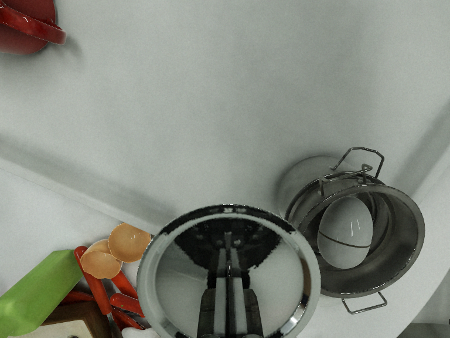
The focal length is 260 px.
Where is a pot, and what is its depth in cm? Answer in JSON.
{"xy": [329, 166], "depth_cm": 22.6}
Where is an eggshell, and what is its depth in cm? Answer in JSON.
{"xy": [101, 254], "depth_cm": 31.6}
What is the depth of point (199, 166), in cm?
28.1
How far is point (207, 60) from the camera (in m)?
0.250
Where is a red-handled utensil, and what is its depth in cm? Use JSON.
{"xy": [136, 307], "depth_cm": 31.2}
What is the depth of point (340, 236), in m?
0.199
